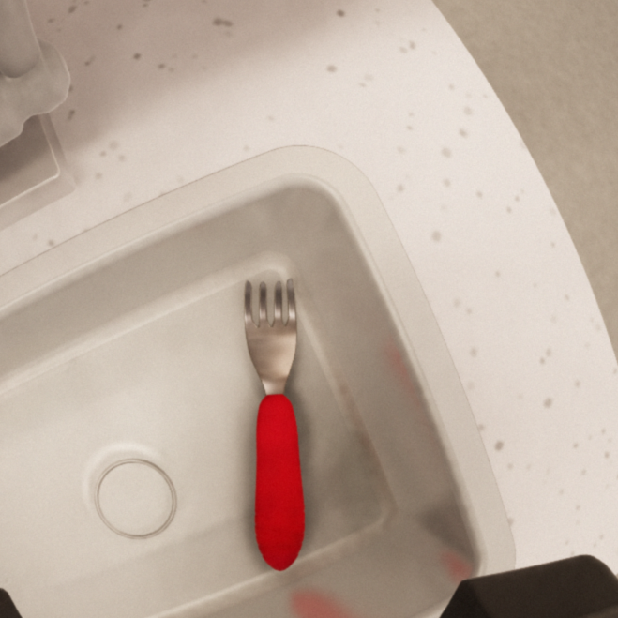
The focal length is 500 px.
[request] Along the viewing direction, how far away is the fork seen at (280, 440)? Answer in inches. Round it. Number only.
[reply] 8
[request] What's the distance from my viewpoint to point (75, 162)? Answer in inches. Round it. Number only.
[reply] 6
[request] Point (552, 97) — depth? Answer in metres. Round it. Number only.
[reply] 0.92
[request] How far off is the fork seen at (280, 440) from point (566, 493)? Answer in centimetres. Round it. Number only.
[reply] 12
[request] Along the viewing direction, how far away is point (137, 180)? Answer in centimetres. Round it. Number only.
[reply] 16
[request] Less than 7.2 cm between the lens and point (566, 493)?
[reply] no
